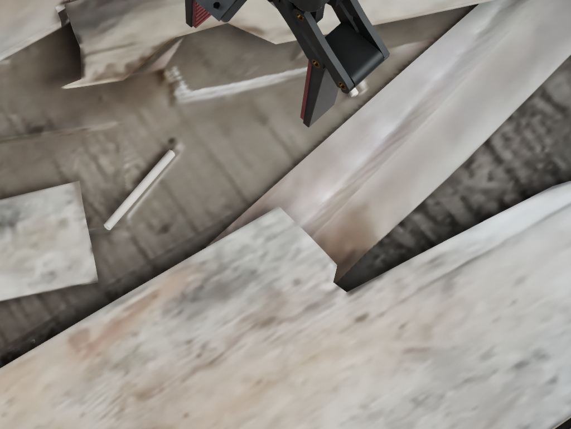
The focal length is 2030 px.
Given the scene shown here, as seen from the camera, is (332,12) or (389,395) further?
(332,12)

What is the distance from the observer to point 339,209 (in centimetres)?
120.2

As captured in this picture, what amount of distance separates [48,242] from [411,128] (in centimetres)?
22.9

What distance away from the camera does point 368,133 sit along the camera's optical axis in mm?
1227

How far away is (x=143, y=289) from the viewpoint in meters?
1.161

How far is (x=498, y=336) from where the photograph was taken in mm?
1165

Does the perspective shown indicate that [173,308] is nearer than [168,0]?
Yes

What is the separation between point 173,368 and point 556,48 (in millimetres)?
319

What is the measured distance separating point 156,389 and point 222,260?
0.283 ft

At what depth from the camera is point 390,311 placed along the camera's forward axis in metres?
1.166

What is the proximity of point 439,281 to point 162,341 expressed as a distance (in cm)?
16.4

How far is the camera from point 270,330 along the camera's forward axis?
1.157m

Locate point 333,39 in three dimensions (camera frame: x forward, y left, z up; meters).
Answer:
(1.109, -0.026, 0.095)

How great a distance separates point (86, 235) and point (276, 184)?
0.117 m

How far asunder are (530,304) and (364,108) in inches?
6.34

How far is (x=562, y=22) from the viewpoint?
1.268m

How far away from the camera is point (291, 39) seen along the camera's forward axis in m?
1.233

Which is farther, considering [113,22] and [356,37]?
[113,22]

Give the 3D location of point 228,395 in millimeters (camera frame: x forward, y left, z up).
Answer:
(1141, 32, -101)

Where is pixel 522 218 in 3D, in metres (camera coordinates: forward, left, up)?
(1.197, -0.140, -0.002)

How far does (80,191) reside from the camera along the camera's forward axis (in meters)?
1.200
